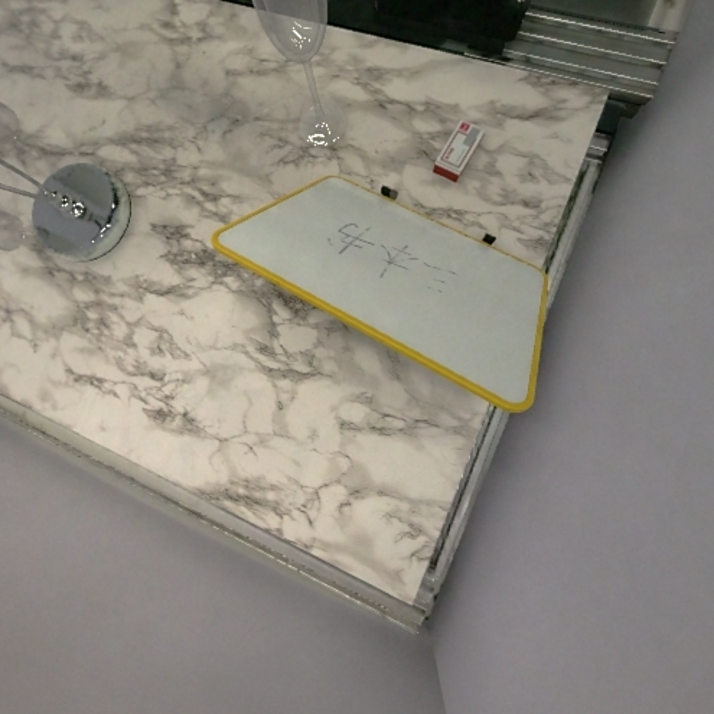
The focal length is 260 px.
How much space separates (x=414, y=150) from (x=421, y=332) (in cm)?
30.7

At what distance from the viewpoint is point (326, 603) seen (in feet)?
1.043

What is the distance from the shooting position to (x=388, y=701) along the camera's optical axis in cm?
24.5

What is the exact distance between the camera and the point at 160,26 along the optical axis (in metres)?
0.422

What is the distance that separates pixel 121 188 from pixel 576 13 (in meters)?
0.690

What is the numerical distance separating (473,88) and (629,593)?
0.551 m

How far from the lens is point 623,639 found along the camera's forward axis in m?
0.146

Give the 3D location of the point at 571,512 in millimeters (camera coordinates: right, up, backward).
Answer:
(178, -128, -208)

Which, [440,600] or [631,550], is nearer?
[631,550]

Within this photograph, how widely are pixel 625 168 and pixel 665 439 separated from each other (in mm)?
366

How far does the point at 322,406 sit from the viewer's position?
1.117 ft

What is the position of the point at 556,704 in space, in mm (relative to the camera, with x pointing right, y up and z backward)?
(131, -228, -166)

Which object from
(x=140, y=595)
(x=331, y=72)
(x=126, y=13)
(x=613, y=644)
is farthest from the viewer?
(x=126, y=13)

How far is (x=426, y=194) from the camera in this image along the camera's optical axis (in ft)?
1.137

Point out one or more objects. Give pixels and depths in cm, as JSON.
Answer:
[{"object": "white board", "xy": [436, 299], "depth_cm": 23.2}, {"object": "silver wine glass rack", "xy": [80, 204], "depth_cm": 38.4}, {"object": "clear wine glass", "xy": [286, 20], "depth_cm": 23.8}]

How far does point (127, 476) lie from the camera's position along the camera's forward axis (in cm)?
39.5

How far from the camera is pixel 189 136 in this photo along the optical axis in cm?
39.8
